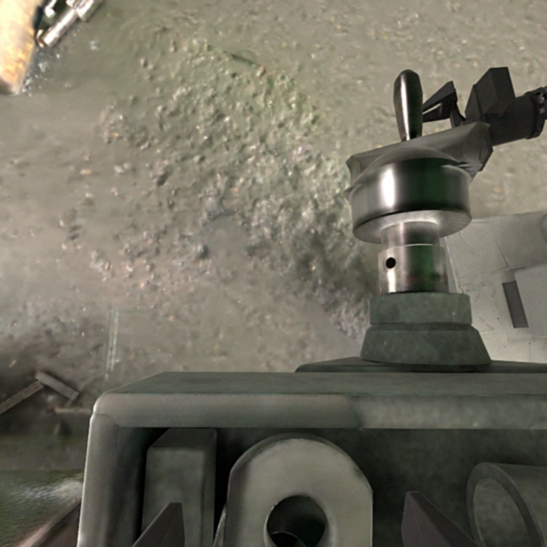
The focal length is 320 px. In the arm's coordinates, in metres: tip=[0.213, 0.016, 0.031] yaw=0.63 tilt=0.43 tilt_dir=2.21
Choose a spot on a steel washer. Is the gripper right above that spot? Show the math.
Steel washer: at (275, 481)
Spot straight below the gripper: (287, 458)
Gap right in the image: about -0.004 m
Gap up in the image: about 0.004 m
Image right, in the arm's axes = (cos(yaw), sin(yaw)) = (cos(0.63), sin(0.63)) = (0.808, 0.589)
Image up, in the arm's axes = (-sin(yaw), cos(yaw)) = (-0.589, 0.808)
Move = gap right * image right + gap up * image up = -0.004 * (0.808, 0.589) + 0.004 * (-0.589, 0.808) = (-0.006, 0.001) m
Goal = tip + move = (0.213, 0.016) + (-0.006, 0.001) = (0.207, 0.017) m
Distance to move = sqrt((-0.006)^2 + 0.001^2) = 0.006 m
Lined up (within 0.02 m)? 0.006 < 0.02, so yes
